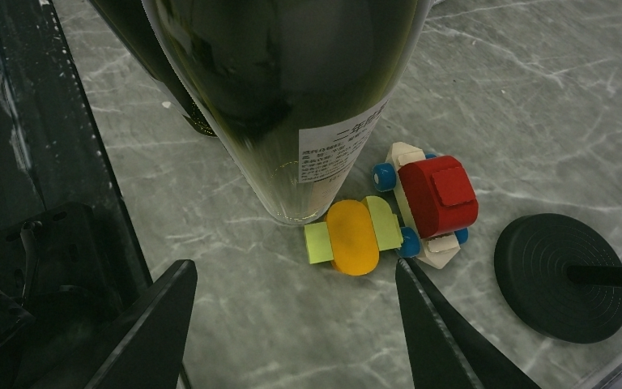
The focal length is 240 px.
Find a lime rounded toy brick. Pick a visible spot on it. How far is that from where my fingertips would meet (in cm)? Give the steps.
Where the fingertips would meet: at (298, 282), depth ~ 10.5 cm
Lime rounded toy brick: at (387, 224), depth ~ 20.5 cm
Forward = object depth - fingertip depth = 20.5 - 10.5 = 10.0 cm
Right of the fingertips ~ 7.1 cm
Down from the fingertips ~ -1.3 cm
Distance = sqrt(forward**2 + right**2 + down**2) = sqrt(10.0**2 + 7.1**2 + (-1.3)**2) = 12.3 cm
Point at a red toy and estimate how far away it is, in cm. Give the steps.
Pixel: (444, 196)
Edges: (427, 158), (453, 231)
Apparent size = sqrt((453 - 427)**2 + (231 - 158)**2) = 77 px
True size ~ 6.0 cm
Depth = focal length * true size / apparent size = 240 * 6.0 / 77 = 18.7 cm
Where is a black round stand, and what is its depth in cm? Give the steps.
Pixel: (542, 265)
Edges: (558, 213), (558, 340)
Apparent size = 340 - 213 = 127 px
True size ~ 11.2 cm
Depth = focal length * true size / apparent size = 240 * 11.2 / 127 = 21.2 cm
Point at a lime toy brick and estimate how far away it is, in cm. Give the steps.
Pixel: (319, 230)
Edges: (314, 223), (321, 261)
Apparent size = sqrt((321 - 314)**2 + (261 - 223)**2) = 39 px
True size ~ 3.2 cm
Depth = focal length * true size / apparent size = 240 * 3.2 / 39 = 19.7 cm
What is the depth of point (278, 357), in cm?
20.3
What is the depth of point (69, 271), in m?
0.185
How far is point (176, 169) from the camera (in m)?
0.244
